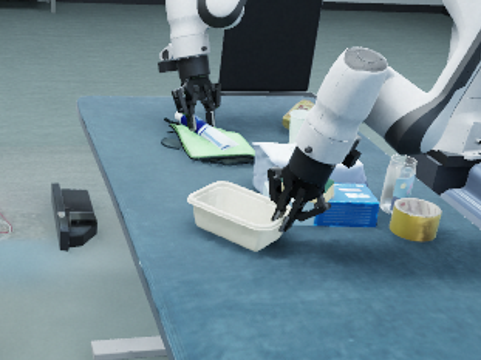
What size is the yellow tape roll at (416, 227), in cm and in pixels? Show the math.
Actual span ≈ 9.0 cm
Edge pixels: (391, 213), (438, 225)
Apparent span = √((438 − 391)² + (225 − 213)²) = 49 px
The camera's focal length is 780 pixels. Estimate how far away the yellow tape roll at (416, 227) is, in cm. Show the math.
Depth = focal length × actual span ÷ apparent span = 780 × 9.0 ÷ 49 = 143.3 cm
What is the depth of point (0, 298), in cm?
260.1
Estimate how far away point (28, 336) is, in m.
2.42
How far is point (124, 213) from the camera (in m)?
1.52
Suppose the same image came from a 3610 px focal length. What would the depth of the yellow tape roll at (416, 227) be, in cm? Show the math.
Depth = focal length × actual span ÷ apparent span = 3610 × 9.0 ÷ 49 = 663.1 cm
